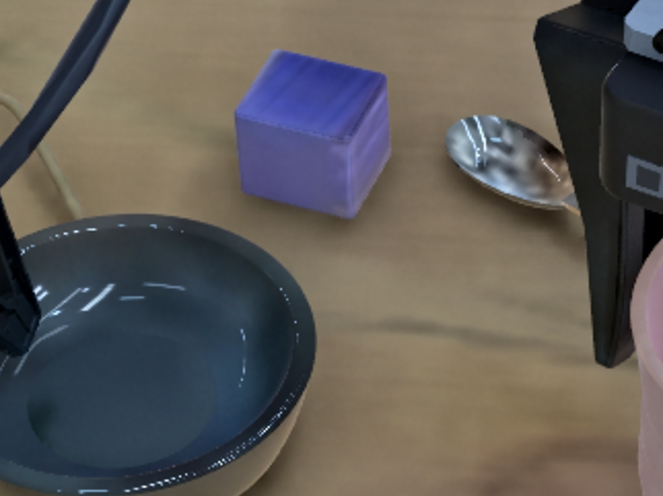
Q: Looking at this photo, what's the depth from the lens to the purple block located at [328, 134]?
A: Looks like 82 cm.
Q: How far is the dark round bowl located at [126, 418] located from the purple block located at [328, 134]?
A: Roughly 10 cm.
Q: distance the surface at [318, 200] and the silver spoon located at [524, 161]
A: ~5 cm
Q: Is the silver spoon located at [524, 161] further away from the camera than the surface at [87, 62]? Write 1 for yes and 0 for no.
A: 1
